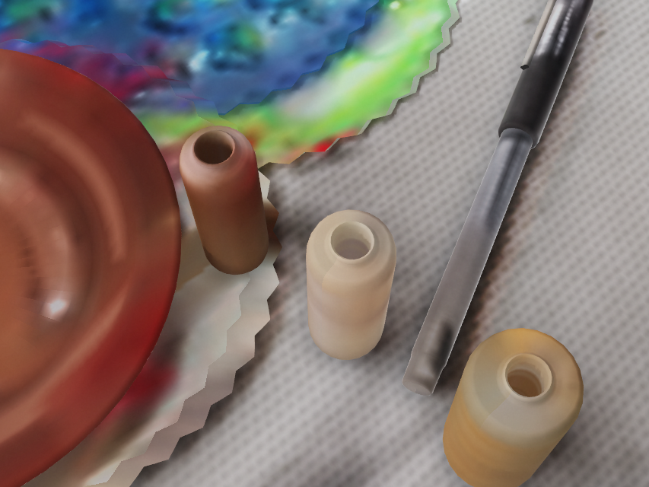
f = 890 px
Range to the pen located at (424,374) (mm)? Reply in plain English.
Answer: The range from the camera to the pen located at (424,374) is 235 mm.
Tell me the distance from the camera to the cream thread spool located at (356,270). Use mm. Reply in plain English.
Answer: In this image, the depth of the cream thread spool located at (356,270) is roughly 198 mm.
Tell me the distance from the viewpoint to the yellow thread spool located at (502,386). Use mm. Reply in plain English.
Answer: The estimated depth of the yellow thread spool located at (502,386) from the camera is 185 mm.
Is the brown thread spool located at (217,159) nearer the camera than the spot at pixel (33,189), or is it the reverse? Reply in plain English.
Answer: Of the brown thread spool located at (217,159) and the spot at pixel (33,189), the camera is closer to the brown thread spool located at (217,159).
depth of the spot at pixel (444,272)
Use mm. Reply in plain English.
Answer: In this image, the depth of the spot at pixel (444,272) is roughly 252 mm.
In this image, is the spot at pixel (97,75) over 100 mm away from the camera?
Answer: Yes
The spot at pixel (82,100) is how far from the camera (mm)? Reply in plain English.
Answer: The distance from the camera to the spot at pixel (82,100) comes out to 265 mm.
